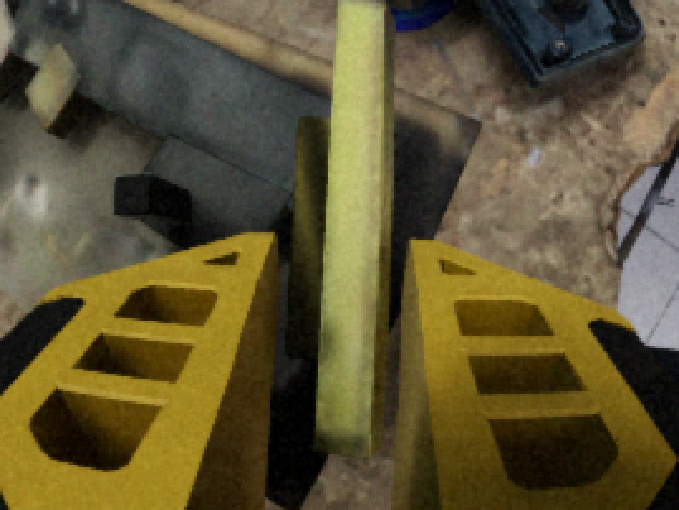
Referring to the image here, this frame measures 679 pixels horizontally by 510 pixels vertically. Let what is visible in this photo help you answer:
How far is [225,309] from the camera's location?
67 mm

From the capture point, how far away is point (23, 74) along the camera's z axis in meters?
0.15

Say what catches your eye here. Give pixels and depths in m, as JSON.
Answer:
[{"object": "dark elongated panel", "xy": [589, 8], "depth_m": 0.203}]

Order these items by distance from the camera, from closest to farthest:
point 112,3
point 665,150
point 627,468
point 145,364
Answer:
point 627,468, point 145,364, point 112,3, point 665,150

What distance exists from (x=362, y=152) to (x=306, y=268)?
21 millimetres

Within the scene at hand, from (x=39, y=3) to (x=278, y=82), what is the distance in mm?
73

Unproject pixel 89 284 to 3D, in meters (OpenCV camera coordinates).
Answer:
(-0.031, 0.004, 0.070)

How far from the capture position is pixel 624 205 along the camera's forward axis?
3.388 feet

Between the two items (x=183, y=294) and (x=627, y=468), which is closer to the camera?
(x=627, y=468)

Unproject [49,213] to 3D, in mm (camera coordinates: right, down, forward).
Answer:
(-75, -8, 142)

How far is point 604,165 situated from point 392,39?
0.15 metres

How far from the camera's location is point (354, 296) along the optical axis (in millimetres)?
89

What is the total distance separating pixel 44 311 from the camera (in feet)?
0.21

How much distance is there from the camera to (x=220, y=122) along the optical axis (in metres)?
0.12

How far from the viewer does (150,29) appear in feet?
0.42

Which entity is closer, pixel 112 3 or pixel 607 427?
pixel 607 427

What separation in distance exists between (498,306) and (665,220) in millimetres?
1125

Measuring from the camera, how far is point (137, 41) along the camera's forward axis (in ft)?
0.42
